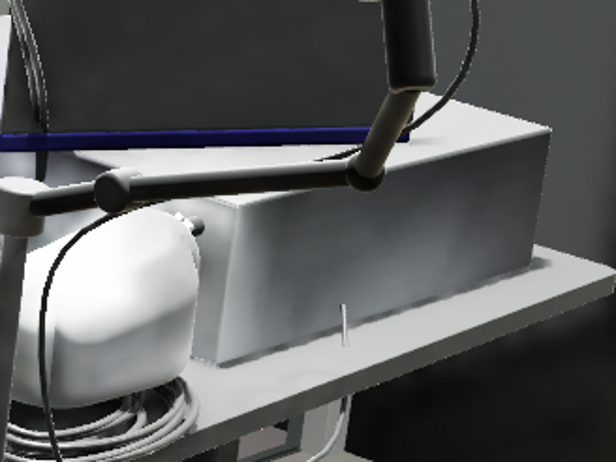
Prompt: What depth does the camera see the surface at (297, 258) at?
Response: 2.1 metres.

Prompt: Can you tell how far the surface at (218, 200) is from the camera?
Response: 2.0 metres.

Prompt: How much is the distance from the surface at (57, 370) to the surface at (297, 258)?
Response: 0.3 metres.

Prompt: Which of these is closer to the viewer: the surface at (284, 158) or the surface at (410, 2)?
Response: The surface at (410, 2).

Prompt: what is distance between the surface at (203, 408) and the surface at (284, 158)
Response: 0.3 metres.

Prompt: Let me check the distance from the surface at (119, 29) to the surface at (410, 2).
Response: 0.7 metres.

